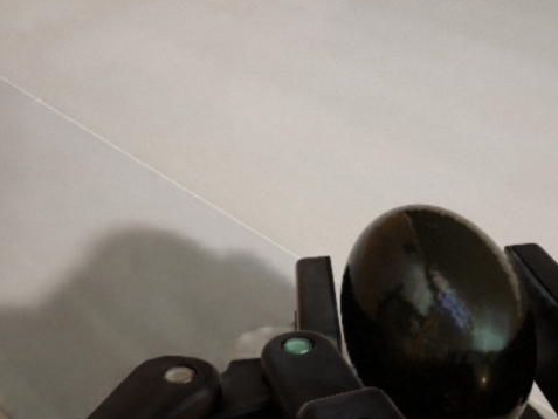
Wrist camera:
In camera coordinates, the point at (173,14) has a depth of 47.5 cm.
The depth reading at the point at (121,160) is 30.8 cm.
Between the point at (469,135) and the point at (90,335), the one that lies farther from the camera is the point at (469,135).
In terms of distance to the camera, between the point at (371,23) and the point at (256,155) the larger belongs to the point at (371,23).
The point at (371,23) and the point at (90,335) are 28.4 cm apart.
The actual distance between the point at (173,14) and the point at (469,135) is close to 21.6 cm.
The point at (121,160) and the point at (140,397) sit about 20.5 cm from each other.
